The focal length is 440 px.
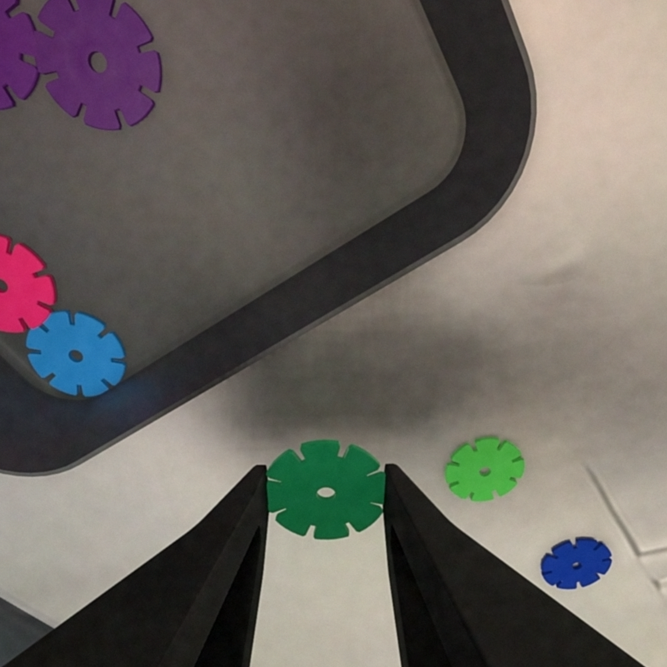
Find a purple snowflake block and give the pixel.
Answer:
(78, 35)

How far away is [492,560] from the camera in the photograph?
67 mm

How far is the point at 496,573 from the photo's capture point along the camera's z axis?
0.063 metres

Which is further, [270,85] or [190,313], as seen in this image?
[190,313]

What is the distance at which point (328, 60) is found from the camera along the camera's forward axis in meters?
0.122

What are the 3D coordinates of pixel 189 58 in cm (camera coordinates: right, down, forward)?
(-3.9, -7.4, 12.1)

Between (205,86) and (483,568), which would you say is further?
(205,86)

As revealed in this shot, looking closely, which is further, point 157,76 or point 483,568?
point 157,76

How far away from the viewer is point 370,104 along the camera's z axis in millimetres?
127

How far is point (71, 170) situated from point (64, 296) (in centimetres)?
4.0

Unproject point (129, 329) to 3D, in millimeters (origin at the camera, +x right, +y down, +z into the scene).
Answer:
(-70, -1, 152)

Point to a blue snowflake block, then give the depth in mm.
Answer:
[562,576], 207 mm

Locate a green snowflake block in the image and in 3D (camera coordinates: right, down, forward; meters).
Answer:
[355, 495], at (0.006, 0.042, 0.114)

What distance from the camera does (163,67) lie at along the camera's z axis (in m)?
0.122

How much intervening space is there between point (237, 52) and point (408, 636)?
14.7 centimetres

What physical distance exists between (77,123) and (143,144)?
0.018m

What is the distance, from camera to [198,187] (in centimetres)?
13.4

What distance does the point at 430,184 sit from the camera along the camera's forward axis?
13.5 centimetres

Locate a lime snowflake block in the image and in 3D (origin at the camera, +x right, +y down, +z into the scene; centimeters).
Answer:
(492, 460), at (6.5, 5.2, 17.9)

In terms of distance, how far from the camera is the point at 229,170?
0.133m

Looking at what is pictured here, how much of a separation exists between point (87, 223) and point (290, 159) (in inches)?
2.60
